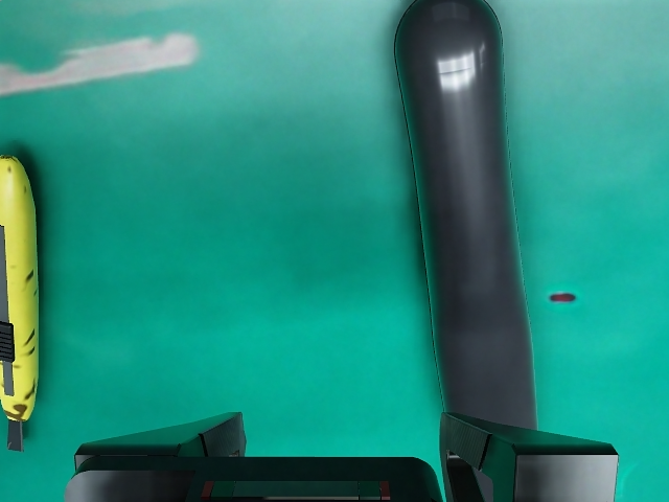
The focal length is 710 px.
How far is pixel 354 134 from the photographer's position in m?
0.233

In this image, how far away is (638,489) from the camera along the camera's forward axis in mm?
327

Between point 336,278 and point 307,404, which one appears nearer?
point 336,278

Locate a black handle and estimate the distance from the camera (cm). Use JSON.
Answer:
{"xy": [450, 134], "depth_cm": 21.2}

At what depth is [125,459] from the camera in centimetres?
13.8

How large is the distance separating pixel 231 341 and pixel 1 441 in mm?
130

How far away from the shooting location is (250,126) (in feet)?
0.766

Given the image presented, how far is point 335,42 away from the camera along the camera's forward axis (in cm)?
21.6

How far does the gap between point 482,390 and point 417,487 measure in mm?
150

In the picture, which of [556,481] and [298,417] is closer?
[556,481]

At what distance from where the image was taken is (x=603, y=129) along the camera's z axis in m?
0.228

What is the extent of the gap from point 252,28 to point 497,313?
0.125 meters

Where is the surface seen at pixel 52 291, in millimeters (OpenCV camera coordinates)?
(-109, 16, 277)

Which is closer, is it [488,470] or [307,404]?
[488,470]

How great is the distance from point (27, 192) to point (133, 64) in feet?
0.193

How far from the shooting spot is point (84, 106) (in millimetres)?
232

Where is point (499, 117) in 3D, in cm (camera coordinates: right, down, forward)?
(4.9, -4.0, 21.4)

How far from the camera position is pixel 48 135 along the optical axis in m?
0.239
